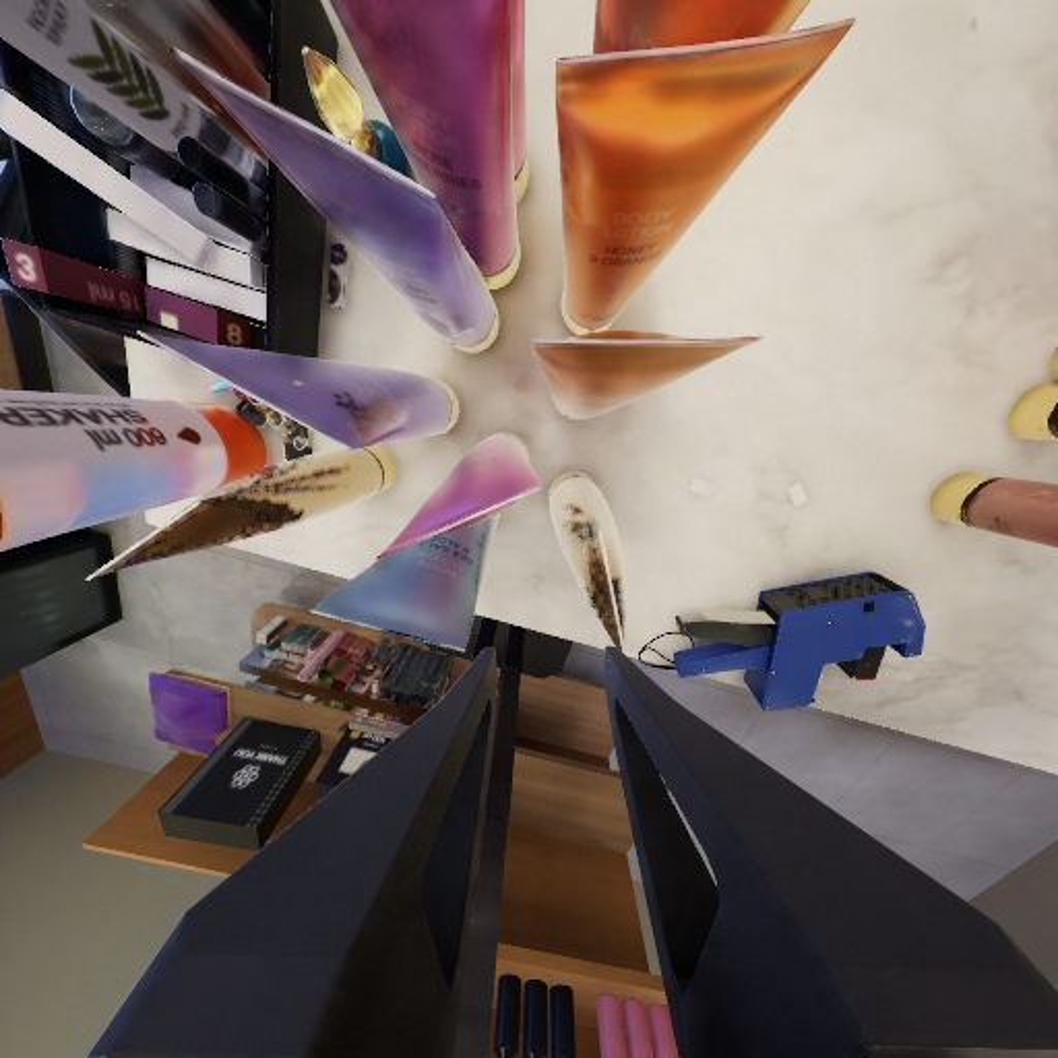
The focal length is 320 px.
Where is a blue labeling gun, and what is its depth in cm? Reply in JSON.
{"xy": [858, 625], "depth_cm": 30.5}
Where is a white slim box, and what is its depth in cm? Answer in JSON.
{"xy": [23, 129], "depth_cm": 19.3}
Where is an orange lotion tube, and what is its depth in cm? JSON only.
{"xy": [651, 110], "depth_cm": 9.5}
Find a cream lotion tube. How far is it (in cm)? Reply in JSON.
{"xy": [587, 552], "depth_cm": 14.7}
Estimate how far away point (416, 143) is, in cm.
13.8
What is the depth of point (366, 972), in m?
0.03
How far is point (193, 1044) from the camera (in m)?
0.03
